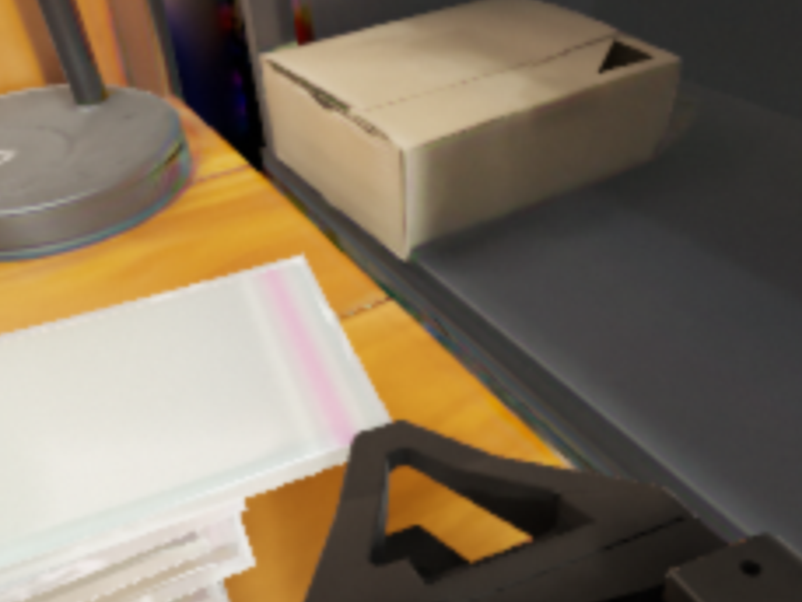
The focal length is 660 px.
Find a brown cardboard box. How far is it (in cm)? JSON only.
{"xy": [460, 120], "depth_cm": 32.3}
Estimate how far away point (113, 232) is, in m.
0.34
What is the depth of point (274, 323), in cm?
21.2
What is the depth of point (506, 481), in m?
0.13
